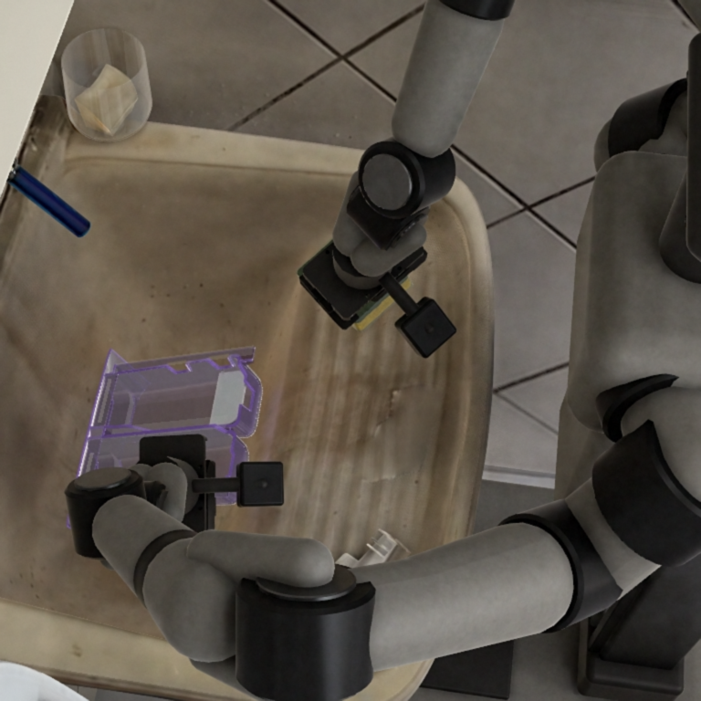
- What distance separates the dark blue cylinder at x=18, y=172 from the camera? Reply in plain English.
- The camera sees the dark blue cylinder at x=18, y=172 at a depth of 3.0 ft.
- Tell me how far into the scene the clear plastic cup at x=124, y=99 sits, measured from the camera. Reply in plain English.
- The depth of the clear plastic cup at x=124, y=99 is 4.0 ft.
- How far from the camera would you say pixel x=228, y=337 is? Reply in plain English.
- The estimated depth of pixel x=228, y=337 from the camera is 4.8 ft.
